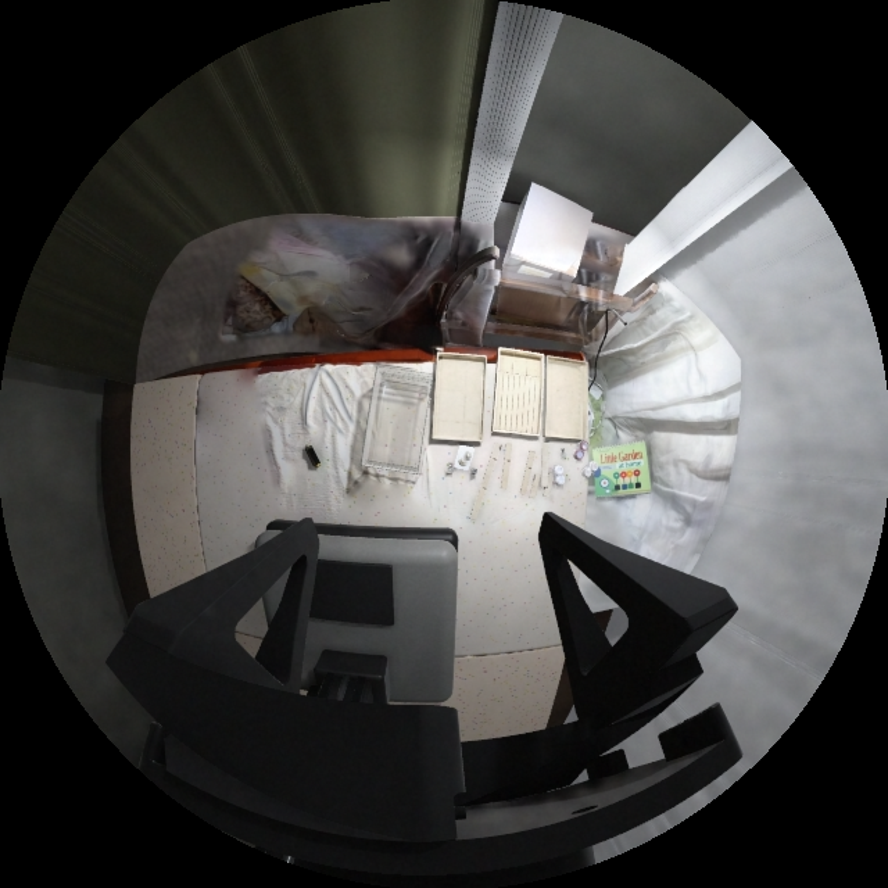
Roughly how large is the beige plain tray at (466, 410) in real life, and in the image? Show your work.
Actual size ≈ 23.0 cm
Edges: (457, 440), (462, 353)
Apparent size = √((462 - 457)² + (440 - 353)²) = 87 px
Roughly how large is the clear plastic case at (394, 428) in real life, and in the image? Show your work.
Actual size ≈ 24.1 cm
Edges: (388, 470), (404, 369)
Apparent size = √((404 - 388)² + (470 - 369)²) = 102 px
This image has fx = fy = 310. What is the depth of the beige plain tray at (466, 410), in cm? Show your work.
Distance from the camera = focal length · actual size / apparent size = 310 · 23.0 / 87 = 82.0 cm
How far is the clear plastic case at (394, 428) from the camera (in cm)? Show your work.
Distance from the camera = focal length · actual size / apparent size = 310 · 24.1 / 102 = 73.2 cm
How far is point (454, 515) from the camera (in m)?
0.79
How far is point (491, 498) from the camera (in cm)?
79.9
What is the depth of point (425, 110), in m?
0.24
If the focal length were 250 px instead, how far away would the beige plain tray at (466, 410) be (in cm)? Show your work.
Distance from the camera = focal length · actual size / apparent size = 250 · 23.0 / 87 = 66.1 cm
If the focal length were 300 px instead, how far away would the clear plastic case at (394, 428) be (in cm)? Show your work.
Distance from the camera = focal length · actual size / apparent size = 300 · 24.1 / 102 = 70.9 cm
